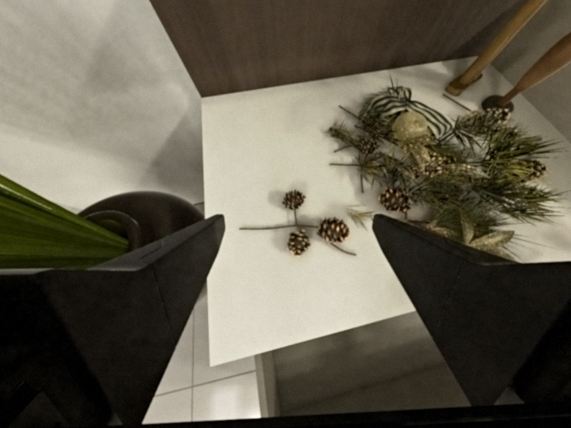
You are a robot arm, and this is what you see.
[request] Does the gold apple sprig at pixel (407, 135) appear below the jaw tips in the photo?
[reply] No.
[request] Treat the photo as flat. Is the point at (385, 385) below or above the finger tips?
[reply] Below.
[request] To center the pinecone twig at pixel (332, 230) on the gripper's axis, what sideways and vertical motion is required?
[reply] Right by 67 mm / down by 115 mm.
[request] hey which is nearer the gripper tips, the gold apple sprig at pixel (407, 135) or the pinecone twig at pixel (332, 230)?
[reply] The pinecone twig.
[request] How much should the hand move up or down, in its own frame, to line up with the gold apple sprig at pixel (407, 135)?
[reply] Up by 30 mm.
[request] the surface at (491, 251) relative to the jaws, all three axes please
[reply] Right by 304 mm / down by 132 mm / forward by 124 mm.
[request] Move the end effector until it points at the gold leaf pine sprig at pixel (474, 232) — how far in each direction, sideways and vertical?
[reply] Right by 293 mm / down by 112 mm.
